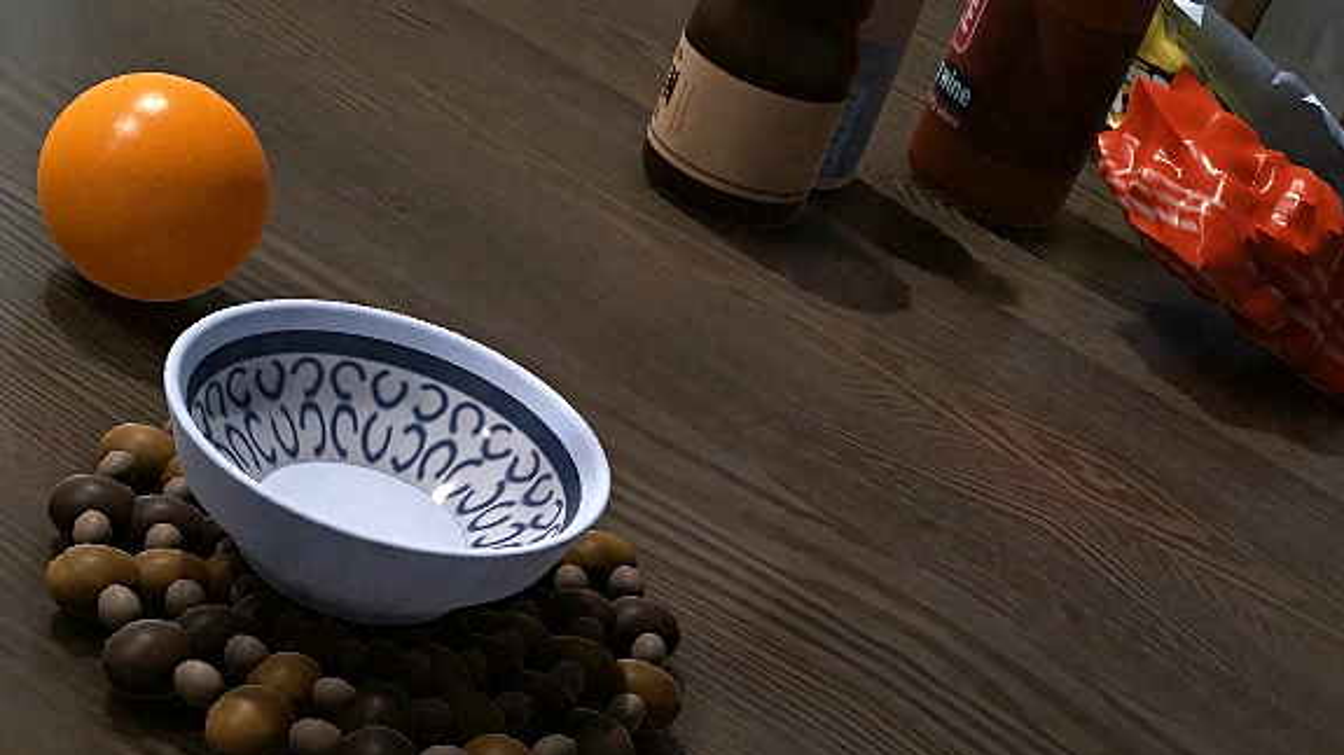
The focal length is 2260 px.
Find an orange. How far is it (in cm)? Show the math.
Location: (125, 160)
Edge pixels: (37, 186), (270, 186)
Size in the image = 270 - 37 = 233 px
Physical size: about 5.7 cm
Distance = focal length * physical size / size in the image = 2260 * 5.7 / 233 = 55.3 cm
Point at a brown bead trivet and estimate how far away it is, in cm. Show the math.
Location: (536, 627)
Edge pixels: (51, 561), (675, 720)
Size in the image = sqrt((675 - 51)^2 + (720 - 561)^2) = 644 px
Physical size: about 13.7 cm
Distance = focal length * physical size / size in the image = 2260 * 13.7 / 644 = 48.1 cm
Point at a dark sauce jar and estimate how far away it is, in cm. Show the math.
Location: (718, 153)
Edge pixels: (710, 217), (786, 7)
Size in the image = sqrt((786 - 710)^2 + (217 - 7)^2) = 223 px
Physical size: about 7.5 cm
Distance = focal length * physical size / size in the image = 2260 * 7.5 / 223 = 76.0 cm
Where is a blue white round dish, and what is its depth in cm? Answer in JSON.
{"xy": [286, 400], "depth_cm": 50.7}
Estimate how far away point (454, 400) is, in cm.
52.1
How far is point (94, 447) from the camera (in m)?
0.527
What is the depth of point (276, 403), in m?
0.505
